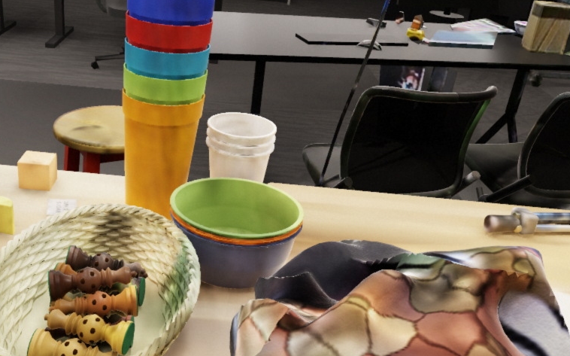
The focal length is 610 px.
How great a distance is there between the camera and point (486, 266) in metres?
0.424

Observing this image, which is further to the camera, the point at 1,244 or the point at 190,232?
the point at 1,244

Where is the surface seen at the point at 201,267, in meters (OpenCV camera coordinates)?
(-0.081, 0.088, 0.593)

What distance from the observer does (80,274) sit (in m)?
0.506

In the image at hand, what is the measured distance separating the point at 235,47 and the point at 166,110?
5.817ft

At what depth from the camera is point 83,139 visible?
1635 millimetres

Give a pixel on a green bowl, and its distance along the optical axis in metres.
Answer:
(207,203), 0.666 metres

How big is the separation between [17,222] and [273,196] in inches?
11.18

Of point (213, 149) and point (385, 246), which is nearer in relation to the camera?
point (385, 246)

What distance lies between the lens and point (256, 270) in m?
0.592

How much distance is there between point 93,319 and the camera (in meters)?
0.476

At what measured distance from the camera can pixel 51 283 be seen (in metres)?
0.493

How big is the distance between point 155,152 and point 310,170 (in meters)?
1.539

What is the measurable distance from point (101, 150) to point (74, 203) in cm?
94.7

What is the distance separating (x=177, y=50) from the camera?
0.606 metres

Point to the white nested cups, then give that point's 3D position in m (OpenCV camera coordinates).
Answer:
[240, 156], at (-0.050, -0.024, 0.683)

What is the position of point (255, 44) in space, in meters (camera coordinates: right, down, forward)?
(-0.120, -0.535, 2.439)

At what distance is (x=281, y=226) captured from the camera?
65.7 cm

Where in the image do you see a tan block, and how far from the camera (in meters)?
[41,170], 0.716 meters

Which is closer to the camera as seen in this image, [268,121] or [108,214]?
[108,214]
